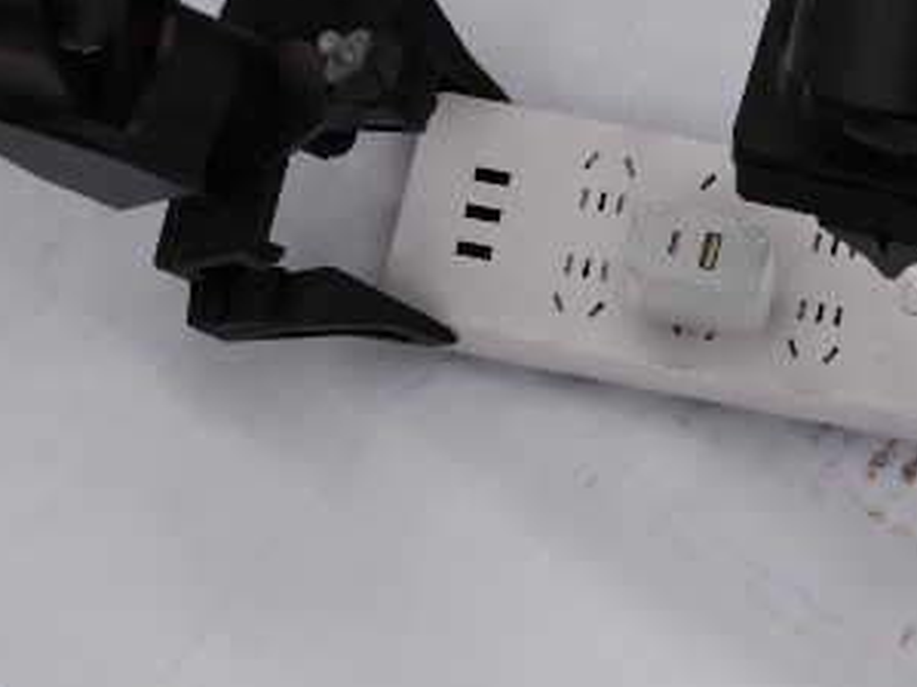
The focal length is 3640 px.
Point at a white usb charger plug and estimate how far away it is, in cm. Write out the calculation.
Position in the image: (725, 283)
Edges: (626, 251), (772, 288)
Size in the image = √((772 - 626)² + (288 - 251)²) = 151 px
Physical size ≈ 5.3 cm
Distance = focal length · physical size / size in the image = 3640 · 5.3 / 151 = 127.8 cm
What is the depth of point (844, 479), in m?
1.276
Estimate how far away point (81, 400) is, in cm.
128.8
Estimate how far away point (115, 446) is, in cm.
128.3
